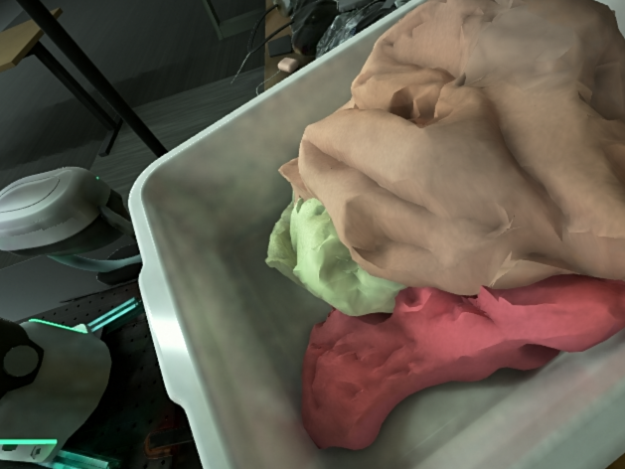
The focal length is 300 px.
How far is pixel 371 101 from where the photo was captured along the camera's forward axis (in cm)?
16.5

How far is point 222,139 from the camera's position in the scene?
23.4cm

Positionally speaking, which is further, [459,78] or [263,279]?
[263,279]

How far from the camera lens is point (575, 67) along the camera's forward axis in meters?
0.116

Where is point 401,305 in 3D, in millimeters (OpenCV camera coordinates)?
(51, 42, 165)

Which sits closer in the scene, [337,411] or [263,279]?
[337,411]

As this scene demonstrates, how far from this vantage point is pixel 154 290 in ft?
0.513

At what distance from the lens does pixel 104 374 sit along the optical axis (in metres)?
0.404

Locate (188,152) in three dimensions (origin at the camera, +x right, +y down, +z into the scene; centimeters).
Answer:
(-9.1, -5.7, 22.7)

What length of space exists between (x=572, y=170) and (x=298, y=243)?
13.7cm

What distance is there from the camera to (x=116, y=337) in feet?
1.559

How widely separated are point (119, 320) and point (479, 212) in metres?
0.547

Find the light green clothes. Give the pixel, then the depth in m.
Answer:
(321, 249), 0.165 m

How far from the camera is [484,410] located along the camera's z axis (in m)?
0.156

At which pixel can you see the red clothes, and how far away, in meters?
(428,342), 0.164 meters

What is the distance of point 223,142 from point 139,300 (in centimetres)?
40.2

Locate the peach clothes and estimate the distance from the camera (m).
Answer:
(510,94), 0.126 m

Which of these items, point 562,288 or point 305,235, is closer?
point 562,288

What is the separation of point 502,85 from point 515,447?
0.137 metres

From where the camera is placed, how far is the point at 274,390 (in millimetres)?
176
